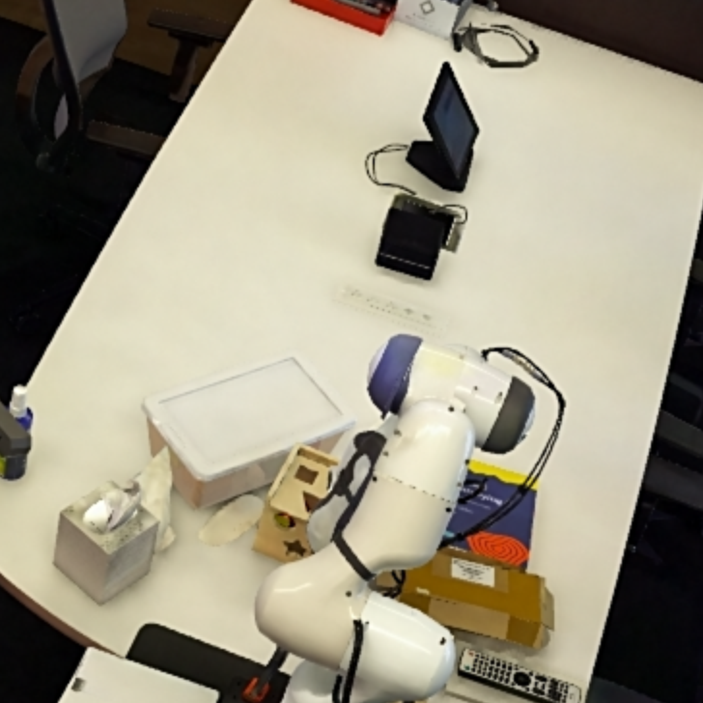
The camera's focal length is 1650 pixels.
The black box near column 396, row 250 has a width of 12cm.
